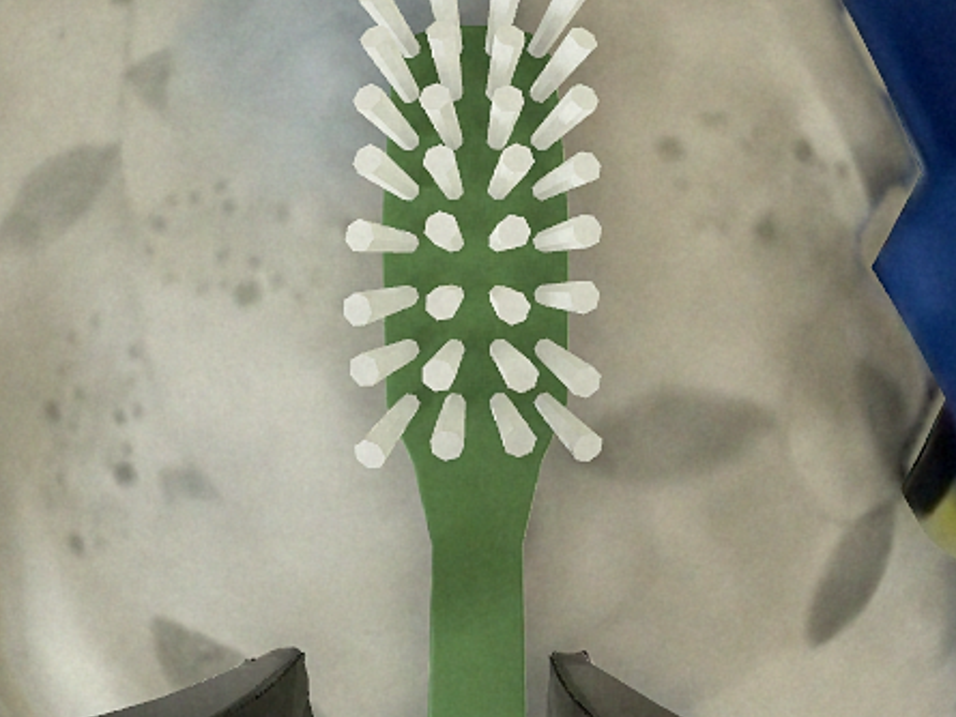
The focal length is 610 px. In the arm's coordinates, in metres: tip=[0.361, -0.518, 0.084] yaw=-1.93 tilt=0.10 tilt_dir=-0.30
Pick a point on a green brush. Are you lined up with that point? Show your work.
Green brush: pixel (473, 142)
Spot straight below the gripper: (431, 659)
Offset right in the image: about 0.006 m
Offset up in the image: about 0.074 m
Image right, in the arm's axes = (cos(yaw), sin(yaw)) = (cos(-1.93), sin(-1.93)) = (-0.352, -0.936)
Image up, in the arm's axes = (-sin(yaw), cos(yaw)) = (0.936, -0.352)
Move = offset right * image right + offset up * image up = 0.006 * (-0.352, -0.936) + 0.074 * (0.936, -0.352) = (0.067, -0.032) m
Target = tip + move = (0.361, -0.518) + (0.067, -0.032) = (0.428, -0.550) m
Distance to move = sqrt(0.067^2 + (-0.032)^2) = 0.074 m
Lined up (within 0.02 m)? 0.074 >= 0.02, so no
